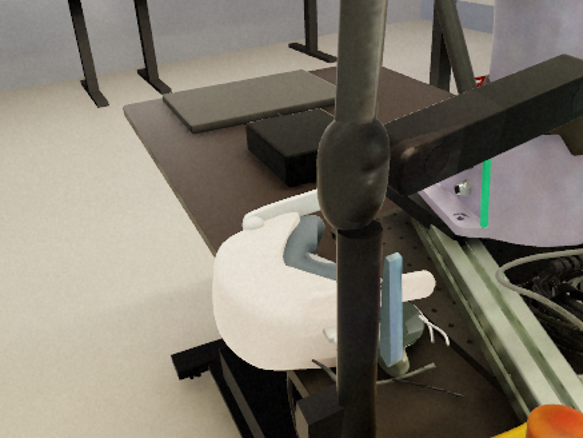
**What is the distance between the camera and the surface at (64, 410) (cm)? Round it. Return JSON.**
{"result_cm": 144}

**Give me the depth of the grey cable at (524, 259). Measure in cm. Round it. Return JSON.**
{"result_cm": 53}

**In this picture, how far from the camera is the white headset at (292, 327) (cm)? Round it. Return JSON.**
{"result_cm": 48}

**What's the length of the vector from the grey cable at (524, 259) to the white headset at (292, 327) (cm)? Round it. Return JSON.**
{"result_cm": 22}

